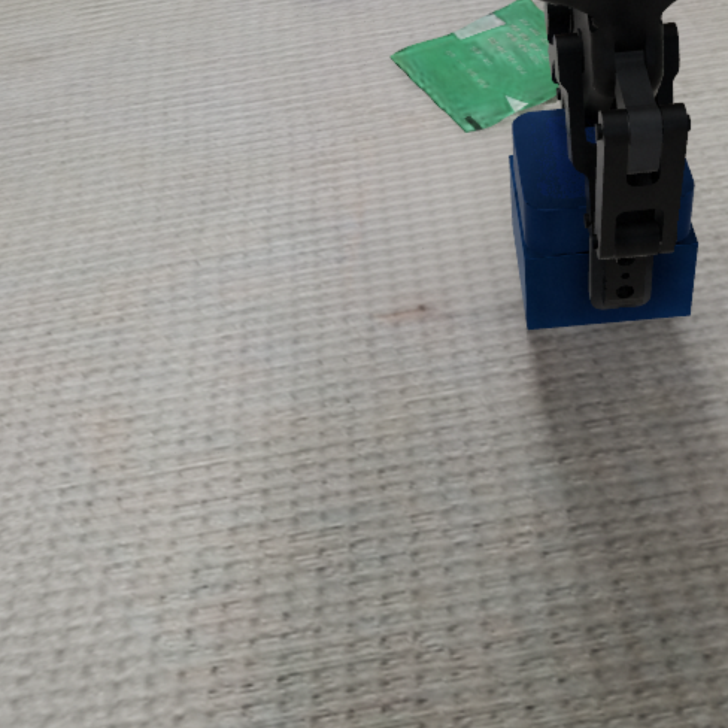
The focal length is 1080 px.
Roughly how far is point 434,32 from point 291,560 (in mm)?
369

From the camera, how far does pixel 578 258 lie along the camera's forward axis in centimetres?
38.6

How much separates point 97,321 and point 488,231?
0.191 m

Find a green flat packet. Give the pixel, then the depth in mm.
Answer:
(461, 61), 611 mm

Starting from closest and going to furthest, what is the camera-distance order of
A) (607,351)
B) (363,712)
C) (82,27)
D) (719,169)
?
1. (363,712)
2. (607,351)
3. (719,169)
4. (82,27)

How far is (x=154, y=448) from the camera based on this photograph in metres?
0.459

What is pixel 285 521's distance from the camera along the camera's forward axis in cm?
42.3

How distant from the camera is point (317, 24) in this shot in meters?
0.673

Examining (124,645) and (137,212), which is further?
(137,212)

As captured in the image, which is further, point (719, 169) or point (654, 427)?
point (719, 169)

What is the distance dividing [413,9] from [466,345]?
294 mm

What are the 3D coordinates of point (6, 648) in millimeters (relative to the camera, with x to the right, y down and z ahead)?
(-129, 102, 407)

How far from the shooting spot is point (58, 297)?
534 millimetres

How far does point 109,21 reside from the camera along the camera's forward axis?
2.354 ft

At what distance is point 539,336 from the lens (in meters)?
0.465

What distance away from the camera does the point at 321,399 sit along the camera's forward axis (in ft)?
1.515

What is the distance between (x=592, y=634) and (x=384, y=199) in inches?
10.11

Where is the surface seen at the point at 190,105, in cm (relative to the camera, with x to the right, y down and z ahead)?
(-10.2, -15.3, 63.3)
